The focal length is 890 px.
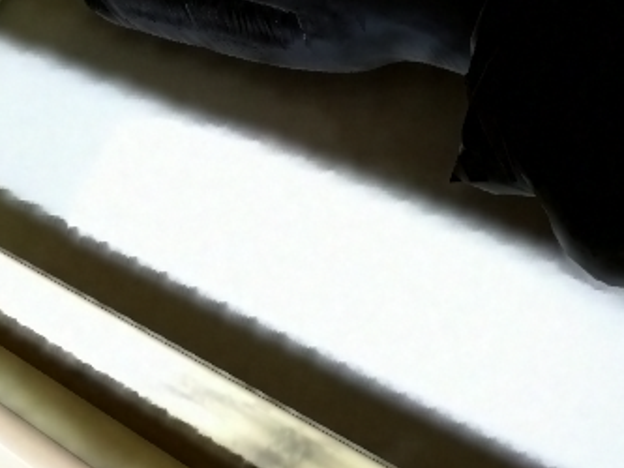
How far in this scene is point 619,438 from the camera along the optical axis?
0.764 ft

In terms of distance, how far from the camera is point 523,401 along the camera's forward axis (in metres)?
0.24

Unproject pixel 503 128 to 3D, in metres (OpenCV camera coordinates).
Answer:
(0.043, -0.024, 0.213)

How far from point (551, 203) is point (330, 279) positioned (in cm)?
7.9

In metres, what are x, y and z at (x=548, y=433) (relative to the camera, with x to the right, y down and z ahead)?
(0.059, 0.051, 0.238)

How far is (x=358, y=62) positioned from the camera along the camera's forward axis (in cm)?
27.0

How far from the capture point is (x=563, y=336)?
0.804ft

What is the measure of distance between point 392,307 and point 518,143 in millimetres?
69

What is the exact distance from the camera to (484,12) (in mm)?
218

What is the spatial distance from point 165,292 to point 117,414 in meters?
0.17

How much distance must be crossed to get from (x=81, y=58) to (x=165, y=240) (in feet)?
0.29

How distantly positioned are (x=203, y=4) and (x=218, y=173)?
5.6 cm

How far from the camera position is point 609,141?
0.649ft

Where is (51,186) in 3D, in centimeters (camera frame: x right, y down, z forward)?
(-9.5, -1.7, 31.5)

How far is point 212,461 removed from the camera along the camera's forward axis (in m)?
0.11

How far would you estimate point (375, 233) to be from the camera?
271 mm

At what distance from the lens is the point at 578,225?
0.21 metres
